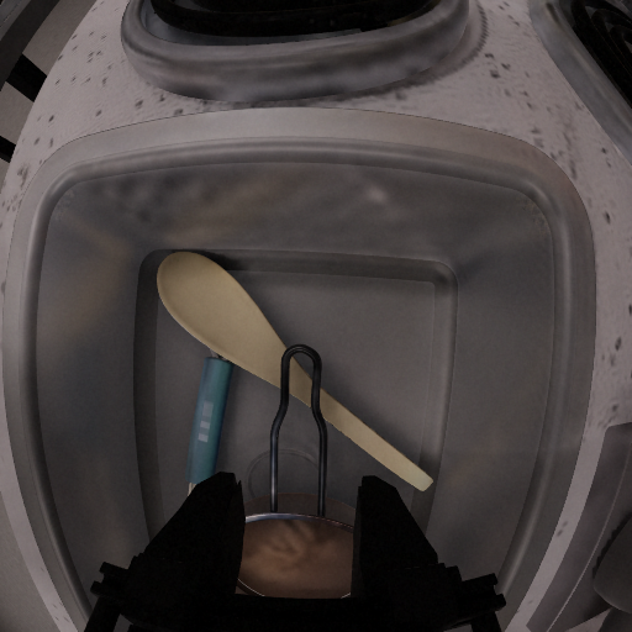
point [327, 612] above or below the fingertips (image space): Below
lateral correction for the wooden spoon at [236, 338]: Left 2.7 centimeters
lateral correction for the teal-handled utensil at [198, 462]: Left 4.6 centimeters
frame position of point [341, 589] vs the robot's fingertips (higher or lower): Lower
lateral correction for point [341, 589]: Right 2.0 centimeters
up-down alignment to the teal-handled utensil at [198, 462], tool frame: Down 1.9 centimeters
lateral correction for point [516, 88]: Right 7.1 centimeters
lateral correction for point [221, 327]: Left 3.4 centimeters
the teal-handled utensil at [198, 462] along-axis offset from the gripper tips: 3.0 centimeters
